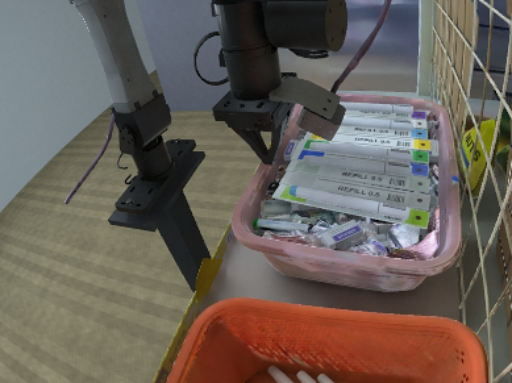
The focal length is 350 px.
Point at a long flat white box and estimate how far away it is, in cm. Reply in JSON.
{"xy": [398, 179], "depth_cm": 41.1}
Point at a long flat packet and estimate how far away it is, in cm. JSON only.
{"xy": [366, 138], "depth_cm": 48.8}
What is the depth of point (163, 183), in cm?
56.9
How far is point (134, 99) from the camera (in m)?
0.47
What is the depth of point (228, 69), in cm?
34.5
